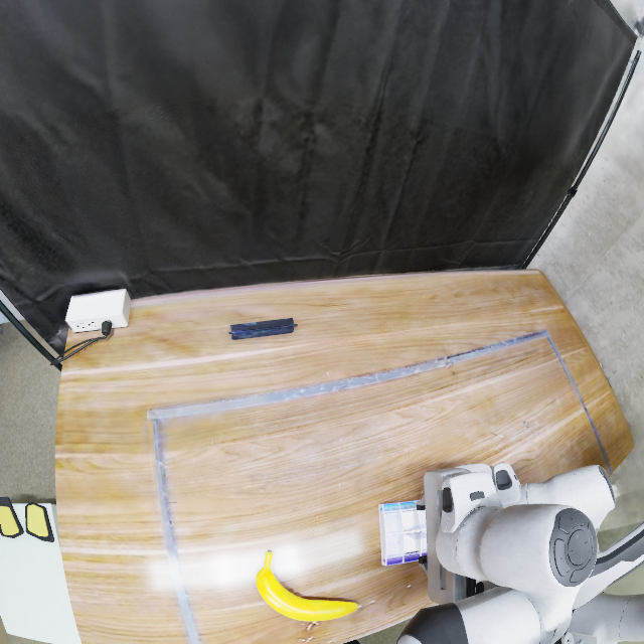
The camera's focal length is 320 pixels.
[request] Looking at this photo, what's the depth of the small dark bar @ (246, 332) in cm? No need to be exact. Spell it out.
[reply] Sixty-two centimetres.
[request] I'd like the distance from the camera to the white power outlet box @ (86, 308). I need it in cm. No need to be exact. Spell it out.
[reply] Fifty-four centimetres.
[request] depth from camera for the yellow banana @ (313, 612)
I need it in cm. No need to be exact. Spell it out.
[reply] Thirty-four centimetres.
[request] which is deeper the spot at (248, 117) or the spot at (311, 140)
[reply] The spot at (311, 140).
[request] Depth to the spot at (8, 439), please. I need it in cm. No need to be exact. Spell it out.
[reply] One hundred centimetres.
